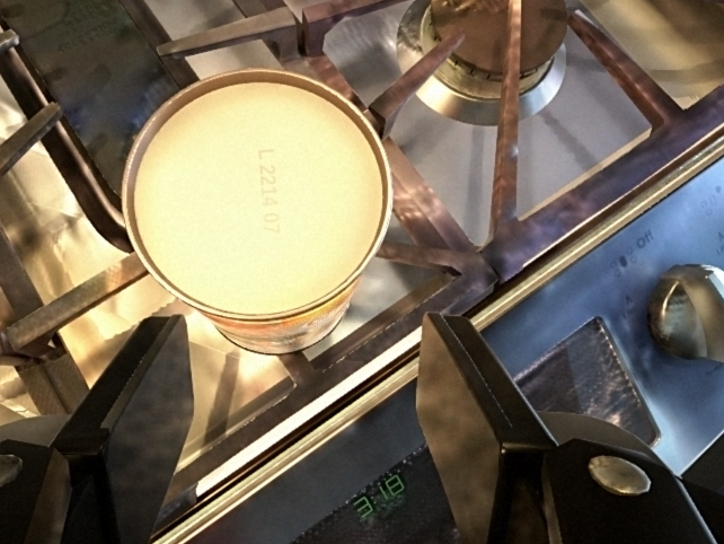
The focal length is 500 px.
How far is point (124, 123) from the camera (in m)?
0.310
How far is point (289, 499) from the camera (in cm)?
23.4
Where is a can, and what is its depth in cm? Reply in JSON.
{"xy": [302, 183], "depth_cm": 14.4}
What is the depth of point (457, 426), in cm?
7.0
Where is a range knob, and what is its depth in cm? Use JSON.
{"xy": [694, 300], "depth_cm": 25.7}
